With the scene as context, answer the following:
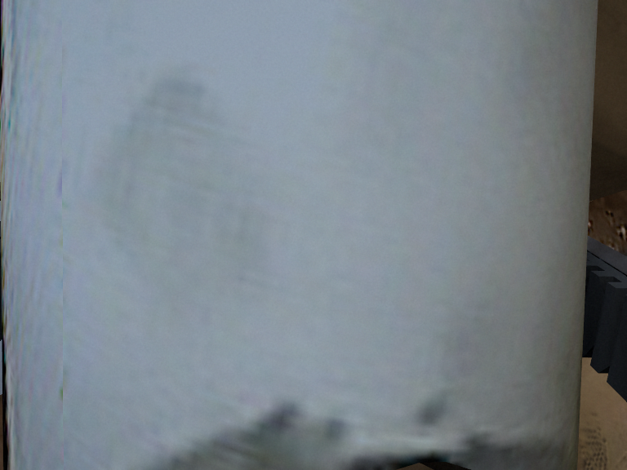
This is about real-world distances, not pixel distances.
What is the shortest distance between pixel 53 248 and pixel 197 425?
0.02 metres

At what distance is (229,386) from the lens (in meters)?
0.05

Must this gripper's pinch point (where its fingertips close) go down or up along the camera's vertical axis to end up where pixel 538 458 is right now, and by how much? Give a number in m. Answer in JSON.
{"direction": "down", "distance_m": 0.021}

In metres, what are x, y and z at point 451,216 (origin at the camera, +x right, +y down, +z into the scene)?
(0.012, -0.002, 0.048)

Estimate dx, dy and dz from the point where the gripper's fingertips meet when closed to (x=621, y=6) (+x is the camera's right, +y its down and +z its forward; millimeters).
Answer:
(124, -92, 117)

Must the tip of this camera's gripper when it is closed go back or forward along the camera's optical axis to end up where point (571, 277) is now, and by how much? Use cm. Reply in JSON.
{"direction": "back", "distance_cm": 3.9}

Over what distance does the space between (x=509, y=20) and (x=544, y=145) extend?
12 millimetres

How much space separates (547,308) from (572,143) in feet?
0.06

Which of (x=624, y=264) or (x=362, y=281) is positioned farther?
(x=624, y=264)

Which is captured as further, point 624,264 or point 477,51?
point 624,264

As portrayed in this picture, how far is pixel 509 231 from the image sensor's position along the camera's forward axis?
5.1cm

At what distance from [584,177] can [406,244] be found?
28mm

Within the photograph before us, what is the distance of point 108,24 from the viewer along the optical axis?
0.05m

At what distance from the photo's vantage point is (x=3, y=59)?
60 millimetres

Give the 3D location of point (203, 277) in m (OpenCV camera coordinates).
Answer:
(-0.009, 0.004, 0.046)

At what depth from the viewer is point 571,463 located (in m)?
0.06

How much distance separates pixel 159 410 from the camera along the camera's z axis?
4.8 cm

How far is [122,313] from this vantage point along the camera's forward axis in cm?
4.8

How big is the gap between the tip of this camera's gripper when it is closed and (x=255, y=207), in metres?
0.05

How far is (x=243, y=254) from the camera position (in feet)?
0.15

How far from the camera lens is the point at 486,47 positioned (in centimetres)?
4.8

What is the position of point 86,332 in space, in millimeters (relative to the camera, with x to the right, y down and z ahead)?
(-21, 9, 50)

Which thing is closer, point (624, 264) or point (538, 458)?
point (538, 458)

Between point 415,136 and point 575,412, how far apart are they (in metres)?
0.04

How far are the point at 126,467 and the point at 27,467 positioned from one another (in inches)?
0.61
